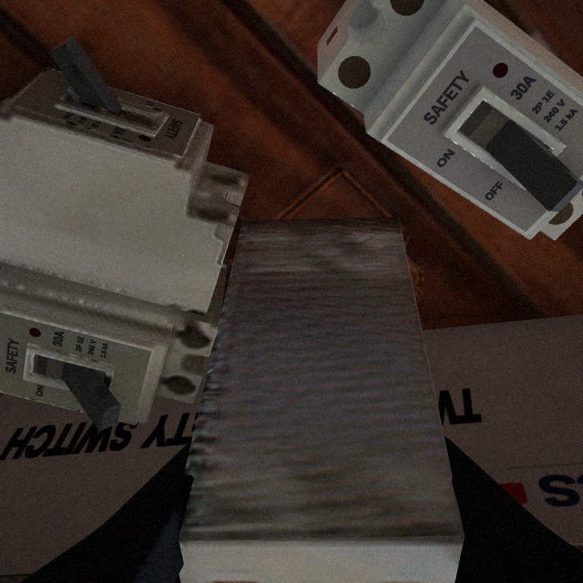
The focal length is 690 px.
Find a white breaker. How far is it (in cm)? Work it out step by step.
Position in the image: (145, 225)
Opposite edges: (86, 284), (136, 94)
Span in the image = √((136 − 86)² + (284 − 94)²) = 196 px
True span ≈ 5.6 cm
Distance = focal length × true span ÷ span in the image = 690 × 5.6 ÷ 196 = 19.7 cm
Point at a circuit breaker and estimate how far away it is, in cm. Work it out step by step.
Position in the image: (338, 398)
Opposite edges: (201, 399), (436, 399)
Span in the image = 436 − 201 = 235 px
True span ≈ 3.5 cm
Distance = focal length × true span ÷ span in the image = 690 × 3.5 ÷ 235 = 10.3 cm
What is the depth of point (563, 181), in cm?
14.6
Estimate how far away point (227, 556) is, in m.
0.09
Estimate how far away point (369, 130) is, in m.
0.16
